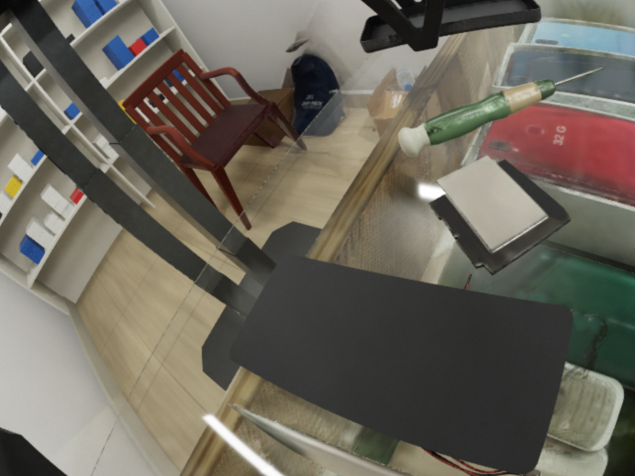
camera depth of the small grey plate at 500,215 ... 4.8 inches
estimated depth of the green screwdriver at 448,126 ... 5.9 inches
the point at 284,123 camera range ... 65.5 inches
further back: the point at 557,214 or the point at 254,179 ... The point at 254,179
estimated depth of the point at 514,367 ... 3.2 inches
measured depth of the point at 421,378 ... 3.6 inches
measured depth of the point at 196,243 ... 73.7 inches
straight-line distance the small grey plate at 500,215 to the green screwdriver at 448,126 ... 2.1 inches
